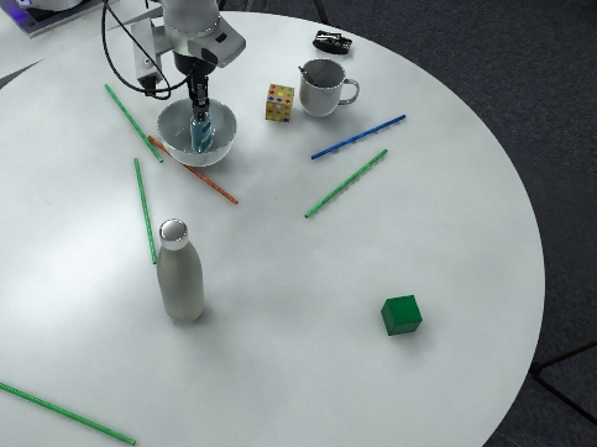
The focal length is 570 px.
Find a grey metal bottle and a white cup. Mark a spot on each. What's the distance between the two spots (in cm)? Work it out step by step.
Grey metal bottle: pixel (179, 279), depth ≈ 82.8 cm
White cup: pixel (328, 85), depth ≈ 124.6 cm
Difference in the image plane ≈ 47.7 cm
Depth difference = 124.6 − 82.8 = 41.8 cm
Total distance = √(difference in the image plane² + depth difference²) = √(47.7² + 41.8²) = 63.4 cm
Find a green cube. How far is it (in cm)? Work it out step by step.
Location: (398, 310)
Edges: (397, 297), (406, 333)
Size in the image = √((406 − 397)² + (333 − 297)²) = 37 px
Real size ≈ 6.4 cm
Depth = focal length × real size / size in the image = 570 × 6.4 / 37 = 98.6 cm
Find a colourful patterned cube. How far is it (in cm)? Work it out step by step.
Location: (277, 103)
Edges: (276, 120), (282, 85)
Size in the image = √((282 − 276)² + (120 − 85)²) = 36 px
Real size ≈ 7.5 cm
Depth = focal length × real size / size in the image = 570 × 7.5 / 36 = 118.8 cm
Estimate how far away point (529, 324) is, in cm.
100.9
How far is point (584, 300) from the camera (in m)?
1.888
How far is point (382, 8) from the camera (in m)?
2.645
